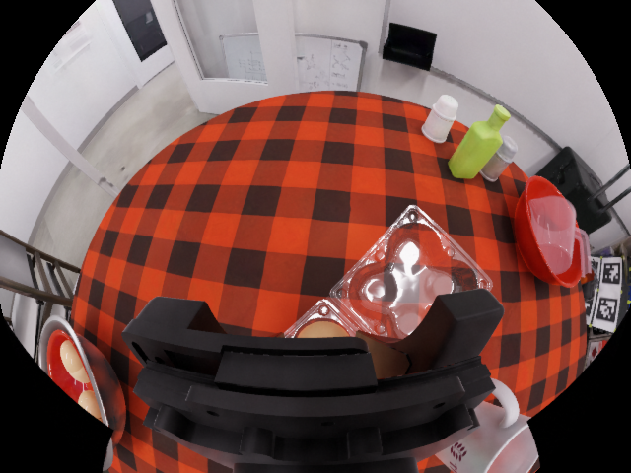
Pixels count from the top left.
### What two moves in the plane normal to the approach direction would put the TCP in line with the clear plastic jug located at (547, 220)? Round it. Say it as you would aloud.
right by thirty centimetres, up by eight centimetres

### What distance is the white shaker located at (439, 132) from the robot's fingertips? Round it. Say it as you would aloud.
thirty-one centimetres

### What lateral offset separates the green bottle from the gripper's fingertips? Round it. Say it as you would aloud.
right by twenty centimetres

### How should I move — left/right, up/down — so the gripper aims at the point at (326, 95)? Round it. Say it as you would aloud.
right by two centimetres, up by twenty-two centimetres

